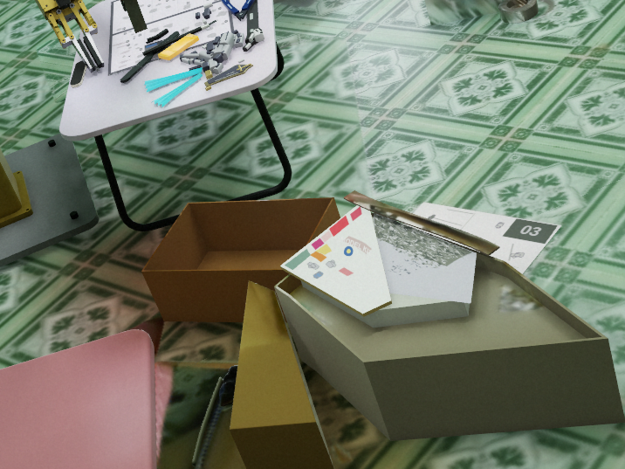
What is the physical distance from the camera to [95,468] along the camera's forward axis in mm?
2069

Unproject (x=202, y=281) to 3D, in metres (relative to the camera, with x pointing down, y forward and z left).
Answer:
(0.081, 2.299, 0.189)

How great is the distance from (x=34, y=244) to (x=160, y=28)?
517 mm

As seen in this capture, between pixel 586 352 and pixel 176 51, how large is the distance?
1158 millimetres

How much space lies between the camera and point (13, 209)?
2.791 meters

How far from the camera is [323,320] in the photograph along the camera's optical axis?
80.74 inches

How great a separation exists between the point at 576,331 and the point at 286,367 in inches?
17.16

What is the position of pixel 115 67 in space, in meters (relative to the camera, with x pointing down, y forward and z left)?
(-0.334, 2.666, 0.394)

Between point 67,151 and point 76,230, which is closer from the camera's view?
point 76,230

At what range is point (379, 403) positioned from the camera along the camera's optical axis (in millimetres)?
1943

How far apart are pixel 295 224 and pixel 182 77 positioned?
0.375m

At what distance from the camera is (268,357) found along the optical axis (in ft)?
6.672

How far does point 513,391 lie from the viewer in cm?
188.3

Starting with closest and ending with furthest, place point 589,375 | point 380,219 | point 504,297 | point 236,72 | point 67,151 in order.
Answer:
point 589,375
point 504,297
point 380,219
point 236,72
point 67,151

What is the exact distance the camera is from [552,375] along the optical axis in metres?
1.852

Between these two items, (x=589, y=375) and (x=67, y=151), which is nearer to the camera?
(x=589, y=375)

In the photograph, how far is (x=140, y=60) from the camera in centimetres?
266.0
